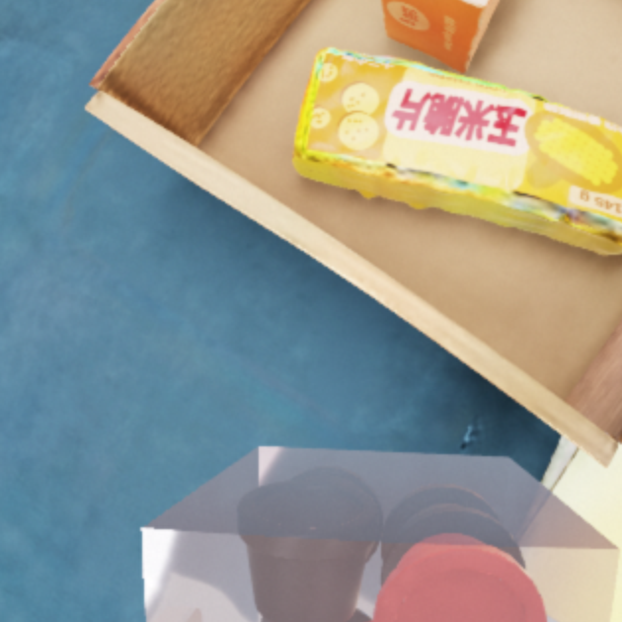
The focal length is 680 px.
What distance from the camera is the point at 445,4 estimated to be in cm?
28.6

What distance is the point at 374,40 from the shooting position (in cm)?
36.1

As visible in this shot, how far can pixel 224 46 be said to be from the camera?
12.82 inches

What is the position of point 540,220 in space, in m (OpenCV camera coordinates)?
(0.107, -0.046, 0.312)

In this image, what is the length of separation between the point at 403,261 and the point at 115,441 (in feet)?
0.610

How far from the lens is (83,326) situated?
0.377 metres

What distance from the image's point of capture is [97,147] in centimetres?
38.2

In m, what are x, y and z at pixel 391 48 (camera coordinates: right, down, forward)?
(0.041, -0.146, 0.360)

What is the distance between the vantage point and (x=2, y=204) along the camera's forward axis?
388mm

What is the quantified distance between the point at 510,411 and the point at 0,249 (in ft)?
1.010

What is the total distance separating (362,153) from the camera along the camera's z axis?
30.9 cm

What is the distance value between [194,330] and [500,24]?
0.239 meters

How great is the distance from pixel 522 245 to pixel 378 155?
0.308 ft

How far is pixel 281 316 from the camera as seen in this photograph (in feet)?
1.190

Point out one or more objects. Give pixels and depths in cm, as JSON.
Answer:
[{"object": "yellow snack pack", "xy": [474, 123], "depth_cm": 30.4}]
